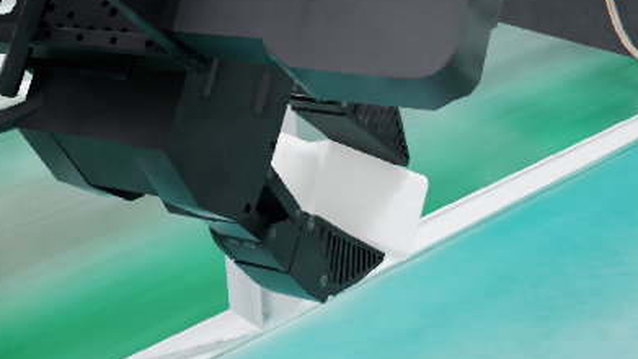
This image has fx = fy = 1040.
If I'm looking through this camera, how far away is the point at (377, 69)? Measure in metres.
Measured from the camera, the point at (377, 69) is 0.231 m away.

Between the point at (82, 155) and the point at (315, 232), what's closest to the camera?
Comparing how far the point at (82, 155) and the point at (315, 232) are from the camera, the nearer is the point at (82, 155).

what depth is the point at (317, 77) at
Measure in metres.
From the lens, the point at (317, 77) is about 0.243 m away.

how about the point at (369, 204), is it farther than 0.3 m from the camera
Write 1 for yes and 0 for no.
1

